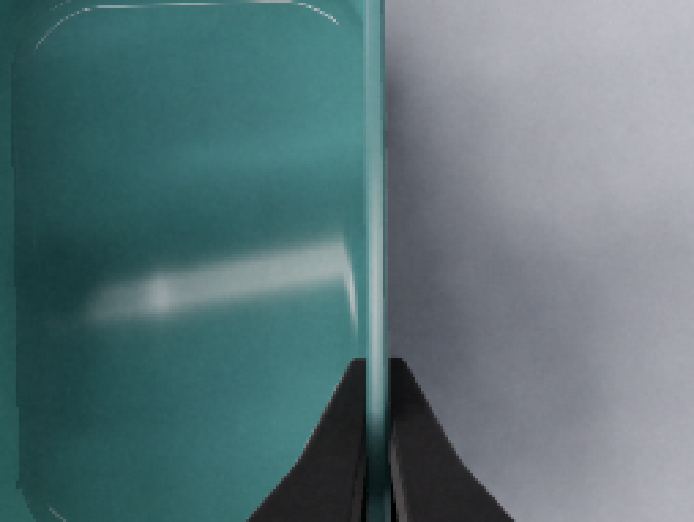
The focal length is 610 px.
Question: Depth reading at the point at (195, 345)? Give it in inches. Round it.
Answer: 10 in

Question: What's the depth of the point at (340, 132) in this frame? Give it in inches. Round it.
Answer: 9 in

Question: Determine the distance from the point at (550, 34) to the point at (340, 132). Give it in inches. Round it.
Answer: 3 in

